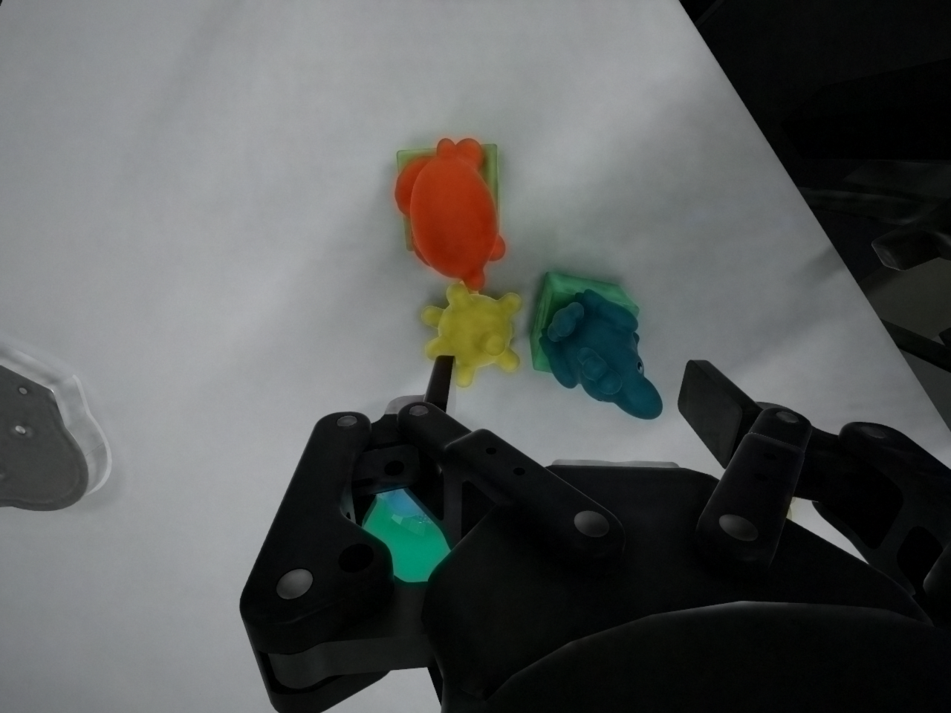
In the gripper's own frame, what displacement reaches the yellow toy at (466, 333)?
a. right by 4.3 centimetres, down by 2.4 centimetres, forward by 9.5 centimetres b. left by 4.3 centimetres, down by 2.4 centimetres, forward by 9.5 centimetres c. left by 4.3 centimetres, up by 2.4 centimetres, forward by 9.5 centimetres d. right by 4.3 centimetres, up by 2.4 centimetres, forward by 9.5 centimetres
b. left by 4.3 centimetres, down by 2.4 centimetres, forward by 9.5 centimetres
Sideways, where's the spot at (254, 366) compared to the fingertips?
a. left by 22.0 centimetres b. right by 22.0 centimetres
a. left by 22.0 centimetres
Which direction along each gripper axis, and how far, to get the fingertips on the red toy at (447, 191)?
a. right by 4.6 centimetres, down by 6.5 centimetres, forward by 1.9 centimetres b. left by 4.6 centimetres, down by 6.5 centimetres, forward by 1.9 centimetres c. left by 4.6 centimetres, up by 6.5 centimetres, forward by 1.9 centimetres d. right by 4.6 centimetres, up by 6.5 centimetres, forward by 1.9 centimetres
c. left by 4.6 centimetres, up by 6.5 centimetres, forward by 1.9 centimetres
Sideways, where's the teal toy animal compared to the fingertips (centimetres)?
right by 1.9 centimetres
